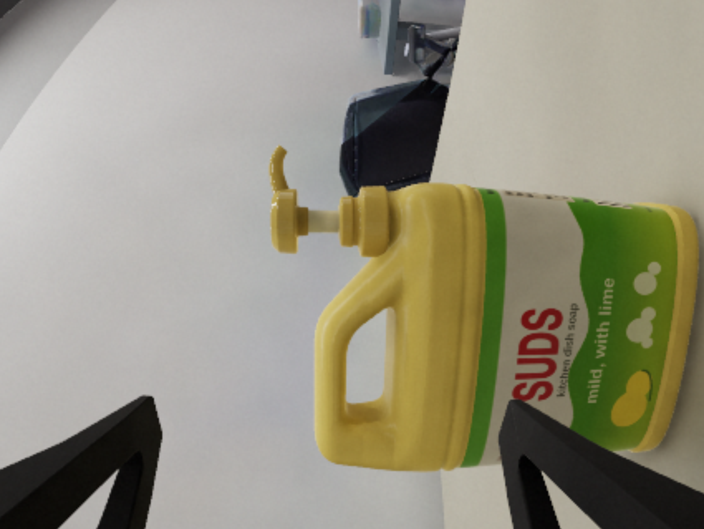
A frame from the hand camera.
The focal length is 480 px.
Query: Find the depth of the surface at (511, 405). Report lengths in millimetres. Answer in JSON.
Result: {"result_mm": 112}
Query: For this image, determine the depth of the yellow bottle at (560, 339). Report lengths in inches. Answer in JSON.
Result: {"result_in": 8.6}
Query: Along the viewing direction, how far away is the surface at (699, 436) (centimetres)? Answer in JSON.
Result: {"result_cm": 20.6}
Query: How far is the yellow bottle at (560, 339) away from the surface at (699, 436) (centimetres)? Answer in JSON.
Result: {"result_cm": 10.8}
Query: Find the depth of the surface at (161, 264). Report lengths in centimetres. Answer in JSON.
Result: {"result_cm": 101.8}
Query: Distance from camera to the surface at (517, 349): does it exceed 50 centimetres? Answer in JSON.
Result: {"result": false}
